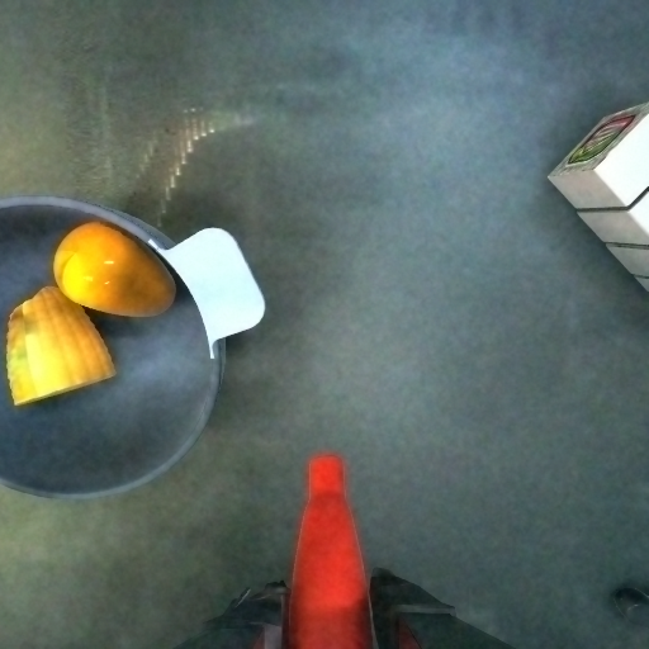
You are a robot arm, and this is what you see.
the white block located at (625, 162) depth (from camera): 6.9 inches
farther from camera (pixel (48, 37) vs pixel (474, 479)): pixel (474, 479)
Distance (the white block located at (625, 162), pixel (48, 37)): 9.5 inches
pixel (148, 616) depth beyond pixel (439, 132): 2.1 inches
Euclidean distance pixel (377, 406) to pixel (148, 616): 7.2 inches
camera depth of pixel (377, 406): 9.2 inches
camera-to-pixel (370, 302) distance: 8.7 inches
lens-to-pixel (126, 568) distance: 9.9 inches
